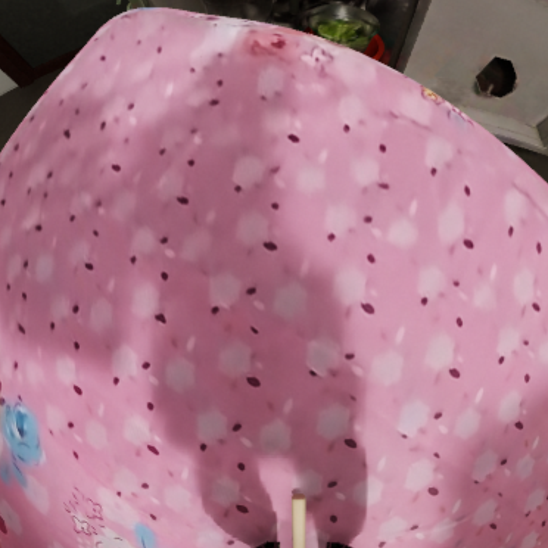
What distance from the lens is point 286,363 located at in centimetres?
14.3

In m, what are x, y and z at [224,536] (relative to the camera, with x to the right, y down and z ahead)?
(-0.028, 0.131, 0.127)

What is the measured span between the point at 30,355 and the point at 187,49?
0.709ft

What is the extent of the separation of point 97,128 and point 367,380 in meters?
0.215

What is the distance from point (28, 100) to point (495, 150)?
1.879 metres

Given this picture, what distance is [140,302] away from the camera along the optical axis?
154 millimetres

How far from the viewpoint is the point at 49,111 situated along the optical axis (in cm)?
18.7

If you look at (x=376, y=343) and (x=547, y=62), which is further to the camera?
(x=547, y=62)

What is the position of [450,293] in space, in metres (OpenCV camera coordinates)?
(0.084, 0.007, 0.143)

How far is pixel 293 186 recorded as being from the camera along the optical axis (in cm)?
15.9

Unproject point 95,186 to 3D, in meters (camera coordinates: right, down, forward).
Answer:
(-0.104, -0.054, 0.170)

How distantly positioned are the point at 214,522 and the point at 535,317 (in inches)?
7.95

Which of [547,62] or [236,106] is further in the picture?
[547,62]

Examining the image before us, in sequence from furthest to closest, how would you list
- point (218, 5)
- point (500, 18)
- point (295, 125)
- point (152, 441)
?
point (218, 5)
point (500, 18)
point (295, 125)
point (152, 441)

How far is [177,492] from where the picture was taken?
0.134 meters

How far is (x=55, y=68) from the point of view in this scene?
117.5 centimetres

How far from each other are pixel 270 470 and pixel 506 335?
0.448ft

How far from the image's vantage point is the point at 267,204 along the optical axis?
0.519 feet

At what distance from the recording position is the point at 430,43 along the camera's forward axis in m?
0.668

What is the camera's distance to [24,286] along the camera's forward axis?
163 mm

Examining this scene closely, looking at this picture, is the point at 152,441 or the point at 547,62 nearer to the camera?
the point at 152,441

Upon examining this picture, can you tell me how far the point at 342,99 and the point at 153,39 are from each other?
149mm

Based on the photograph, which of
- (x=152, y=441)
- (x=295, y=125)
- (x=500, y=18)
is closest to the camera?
(x=152, y=441)
